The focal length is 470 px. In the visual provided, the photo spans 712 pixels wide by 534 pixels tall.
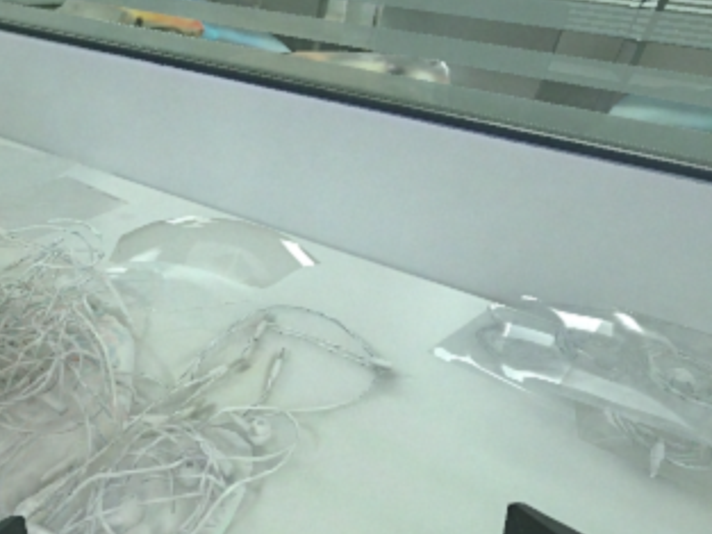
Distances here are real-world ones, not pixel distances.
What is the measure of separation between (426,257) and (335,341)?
5.26 inches

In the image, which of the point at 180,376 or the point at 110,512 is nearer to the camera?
the point at 110,512

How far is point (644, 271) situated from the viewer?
0.383 m

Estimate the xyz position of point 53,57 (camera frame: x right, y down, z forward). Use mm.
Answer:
(-332, -226, 462)

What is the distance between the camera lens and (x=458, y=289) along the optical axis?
17.06 inches

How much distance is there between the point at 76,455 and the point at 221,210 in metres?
0.317

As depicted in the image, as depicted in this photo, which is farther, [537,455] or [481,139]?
[481,139]

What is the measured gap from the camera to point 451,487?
0.255m

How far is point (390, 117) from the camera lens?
0.388m

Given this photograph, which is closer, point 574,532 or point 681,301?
point 574,532

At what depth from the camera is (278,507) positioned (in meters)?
0.219

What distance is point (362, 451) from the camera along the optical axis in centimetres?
26.0

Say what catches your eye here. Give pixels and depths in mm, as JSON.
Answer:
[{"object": "clear plastic sheet", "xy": [233, 257], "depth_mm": 365}]

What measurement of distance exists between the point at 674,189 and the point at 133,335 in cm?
36.9

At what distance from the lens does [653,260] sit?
379mm

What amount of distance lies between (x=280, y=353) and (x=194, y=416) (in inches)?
2.86

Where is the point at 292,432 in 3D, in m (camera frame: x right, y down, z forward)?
(-0.040, 0.093, 0.258)

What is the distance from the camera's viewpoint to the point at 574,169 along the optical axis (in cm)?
36.8
